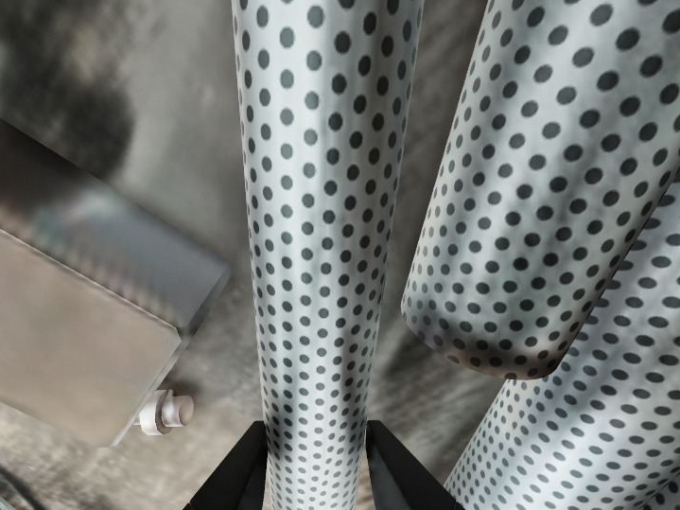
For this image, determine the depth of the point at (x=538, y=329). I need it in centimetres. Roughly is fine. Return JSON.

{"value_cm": 7}

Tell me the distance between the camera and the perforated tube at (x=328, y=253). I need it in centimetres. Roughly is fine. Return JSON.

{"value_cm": 6}

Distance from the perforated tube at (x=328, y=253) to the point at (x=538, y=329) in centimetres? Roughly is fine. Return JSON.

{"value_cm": 5}

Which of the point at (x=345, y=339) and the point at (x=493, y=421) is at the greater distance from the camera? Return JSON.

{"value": "point at (x=493, y=421)"}

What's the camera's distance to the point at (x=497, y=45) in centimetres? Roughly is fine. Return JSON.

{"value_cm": 6}

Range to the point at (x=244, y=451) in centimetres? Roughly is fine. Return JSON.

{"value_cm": 8}

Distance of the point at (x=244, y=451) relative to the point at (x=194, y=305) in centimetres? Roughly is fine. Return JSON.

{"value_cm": 4}

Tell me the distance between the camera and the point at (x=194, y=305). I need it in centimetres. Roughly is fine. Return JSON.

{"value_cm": 9}

